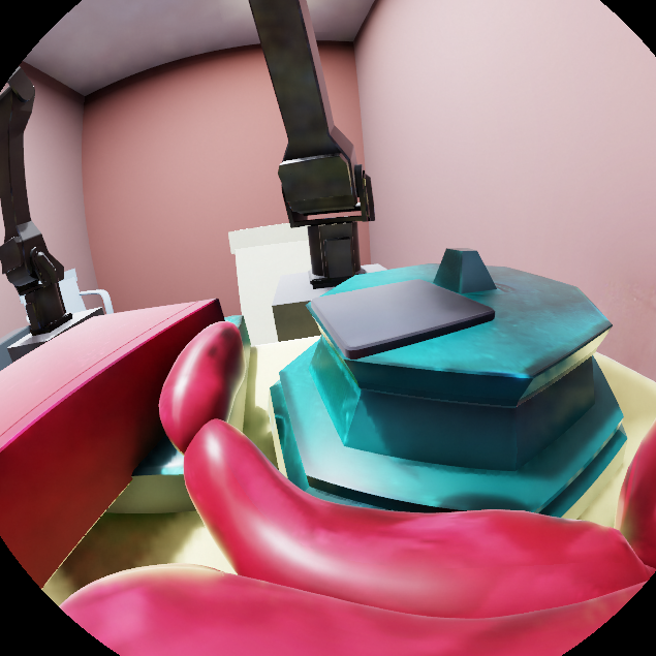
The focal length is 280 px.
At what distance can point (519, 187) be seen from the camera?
2.188 feet

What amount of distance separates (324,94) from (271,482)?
0.269 m

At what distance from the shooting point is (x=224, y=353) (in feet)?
0.241

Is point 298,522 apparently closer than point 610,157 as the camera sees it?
Yes

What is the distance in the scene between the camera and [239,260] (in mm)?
827

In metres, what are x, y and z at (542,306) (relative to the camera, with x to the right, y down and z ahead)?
(0.065, -0.006, 0.067)

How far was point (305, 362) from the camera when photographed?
0.112m

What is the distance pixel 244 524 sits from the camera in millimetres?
40

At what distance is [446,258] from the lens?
0.093 meters

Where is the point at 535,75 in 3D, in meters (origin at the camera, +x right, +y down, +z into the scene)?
(0.598, -0.728, 0.405)

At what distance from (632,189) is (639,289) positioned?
0.230 m

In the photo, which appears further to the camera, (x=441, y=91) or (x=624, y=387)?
(x=441, y=91)

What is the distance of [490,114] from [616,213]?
1.920 feet

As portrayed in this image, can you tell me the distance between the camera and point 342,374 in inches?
3.02

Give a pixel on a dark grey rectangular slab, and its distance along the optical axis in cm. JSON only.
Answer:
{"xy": [355, 330], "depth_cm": 6.4}

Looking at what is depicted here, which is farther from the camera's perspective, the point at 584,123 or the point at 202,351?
the point at 584,123

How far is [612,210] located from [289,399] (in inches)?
31.14

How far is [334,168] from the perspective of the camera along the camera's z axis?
8.52 inches
